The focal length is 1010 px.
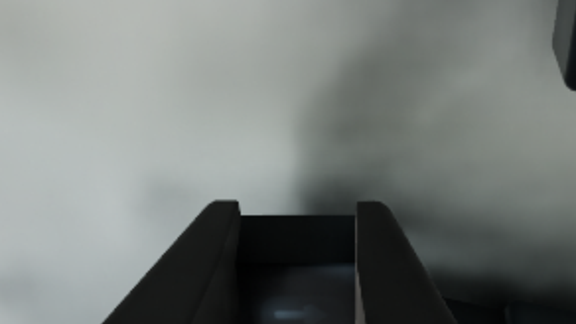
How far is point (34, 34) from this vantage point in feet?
0.36

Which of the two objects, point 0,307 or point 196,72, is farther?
point 0,307

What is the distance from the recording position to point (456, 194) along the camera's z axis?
0.401ft

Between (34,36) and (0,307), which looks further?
(0,307)

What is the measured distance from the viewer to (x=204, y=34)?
0.361 ft

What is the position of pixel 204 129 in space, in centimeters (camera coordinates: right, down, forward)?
(-1.0, -0.4, 11.8)

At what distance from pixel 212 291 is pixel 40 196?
4.4cm

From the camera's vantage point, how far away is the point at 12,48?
112 mm

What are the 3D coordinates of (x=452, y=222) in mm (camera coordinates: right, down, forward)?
(21, 7, 125)

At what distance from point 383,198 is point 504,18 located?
2.8cm

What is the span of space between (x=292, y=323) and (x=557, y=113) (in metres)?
0.04

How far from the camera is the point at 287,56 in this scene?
0.365 feet

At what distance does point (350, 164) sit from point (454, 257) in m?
0.02

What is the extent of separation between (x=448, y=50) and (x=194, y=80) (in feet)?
0.09

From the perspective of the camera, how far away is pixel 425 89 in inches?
4.45

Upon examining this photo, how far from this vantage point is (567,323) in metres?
0.13

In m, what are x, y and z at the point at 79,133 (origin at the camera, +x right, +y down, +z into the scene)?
(-0.024, -0.003, 0.119)

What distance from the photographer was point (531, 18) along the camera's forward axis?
0.11 metres

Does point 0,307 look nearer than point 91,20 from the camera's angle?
No

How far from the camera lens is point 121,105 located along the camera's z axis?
0.12m

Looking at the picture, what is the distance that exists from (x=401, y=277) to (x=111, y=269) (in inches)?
2.21
